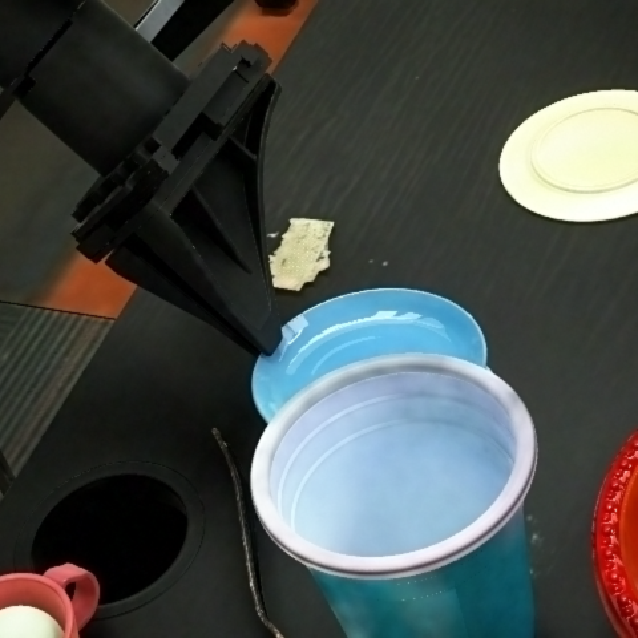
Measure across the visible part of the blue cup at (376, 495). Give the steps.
True span ≈ 9.4 cm
Opposite edges: (251, 495), (526, 495)
Span in pixels = 526 − 251 = 275 px
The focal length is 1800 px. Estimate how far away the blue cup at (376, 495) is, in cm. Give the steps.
Depth = focal length × true span / span in pixels = 1800 × 9.4 / 275 = 61.5 cm
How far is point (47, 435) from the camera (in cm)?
84.4
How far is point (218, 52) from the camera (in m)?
0.768
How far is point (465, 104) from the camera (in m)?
0.934
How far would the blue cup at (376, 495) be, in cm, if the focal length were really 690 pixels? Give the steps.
Depth = focal length × true span / span in pixels = 690 × 9.4 / 275 = 23.6 cm
